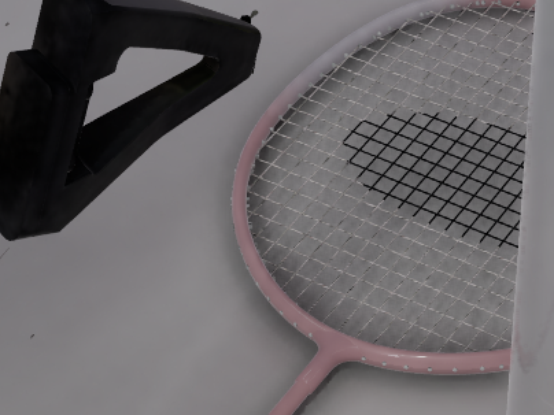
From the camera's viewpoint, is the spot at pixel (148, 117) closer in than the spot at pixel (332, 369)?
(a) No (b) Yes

b

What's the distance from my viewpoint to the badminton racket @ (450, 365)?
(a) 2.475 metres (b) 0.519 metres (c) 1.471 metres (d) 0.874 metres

d

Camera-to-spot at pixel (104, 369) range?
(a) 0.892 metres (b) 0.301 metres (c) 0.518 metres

a

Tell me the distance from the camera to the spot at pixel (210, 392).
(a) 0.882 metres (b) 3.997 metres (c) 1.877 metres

a

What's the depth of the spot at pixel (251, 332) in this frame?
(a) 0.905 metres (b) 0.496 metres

a

